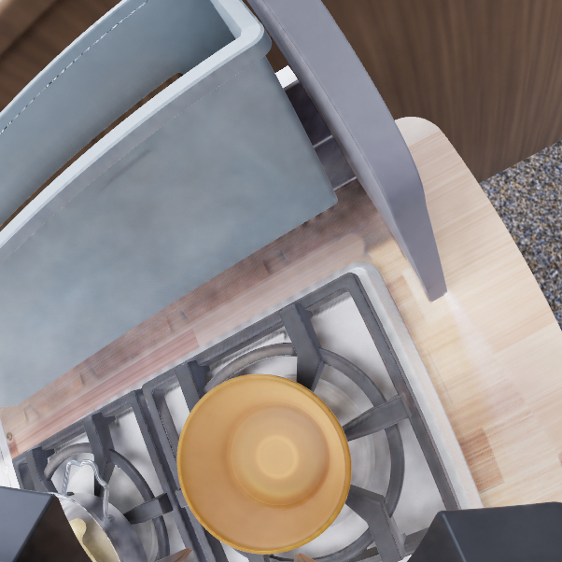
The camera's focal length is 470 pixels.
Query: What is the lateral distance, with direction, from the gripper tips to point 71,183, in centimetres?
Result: 4.3cm to the left or so.
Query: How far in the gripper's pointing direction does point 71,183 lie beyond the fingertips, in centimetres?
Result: About 0.9cm along the axis.
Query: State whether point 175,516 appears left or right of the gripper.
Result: I'm going with left.
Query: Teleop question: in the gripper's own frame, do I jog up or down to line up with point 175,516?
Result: Go down.
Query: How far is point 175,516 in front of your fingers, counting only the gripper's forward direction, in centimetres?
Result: 8.2cm along the approach axis.
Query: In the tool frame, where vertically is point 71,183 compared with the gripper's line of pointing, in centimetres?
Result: Estimate: 12.0cm up.
